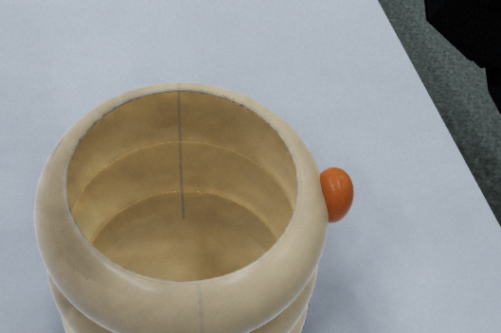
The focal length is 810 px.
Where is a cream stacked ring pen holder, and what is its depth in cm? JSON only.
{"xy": [178, 226], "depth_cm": 37.6}
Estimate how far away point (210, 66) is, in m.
0.435
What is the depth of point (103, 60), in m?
0.431
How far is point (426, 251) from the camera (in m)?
0.383
